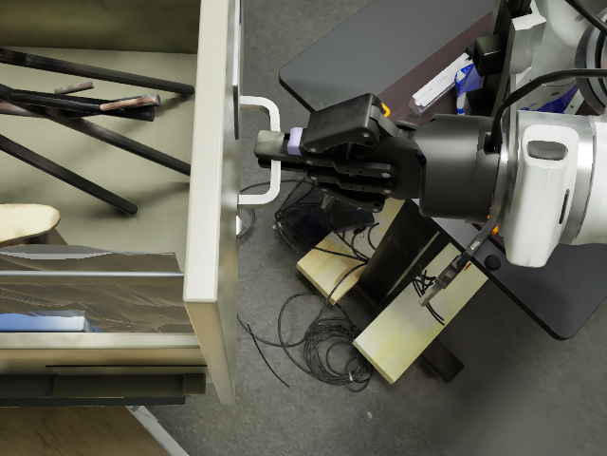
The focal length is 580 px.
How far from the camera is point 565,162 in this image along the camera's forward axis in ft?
1.066

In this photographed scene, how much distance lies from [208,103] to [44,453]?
47.6cm

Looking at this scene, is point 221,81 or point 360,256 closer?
point 221,81

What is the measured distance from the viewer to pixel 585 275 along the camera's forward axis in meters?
0.859

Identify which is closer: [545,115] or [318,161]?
[545,115]

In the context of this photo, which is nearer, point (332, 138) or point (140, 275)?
point (140, 275)

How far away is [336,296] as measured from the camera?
4.803 ft

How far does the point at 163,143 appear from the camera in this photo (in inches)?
21.16

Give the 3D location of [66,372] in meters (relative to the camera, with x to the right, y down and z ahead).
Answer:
(-0.159, 0.097, 0.392)

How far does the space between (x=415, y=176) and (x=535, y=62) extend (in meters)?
0.404

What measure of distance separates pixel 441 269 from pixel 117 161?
44.70 inches

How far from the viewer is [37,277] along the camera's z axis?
0.750 ft

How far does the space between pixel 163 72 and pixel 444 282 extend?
21.23 inches

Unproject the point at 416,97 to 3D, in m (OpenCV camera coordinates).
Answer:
(0.176, -0.203, 0.907)

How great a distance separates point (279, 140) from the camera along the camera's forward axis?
0.439 m

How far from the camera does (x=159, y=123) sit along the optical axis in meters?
0.546

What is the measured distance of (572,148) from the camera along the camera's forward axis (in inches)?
13.64

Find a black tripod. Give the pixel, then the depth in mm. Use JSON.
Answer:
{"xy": [31, 106], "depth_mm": 388}
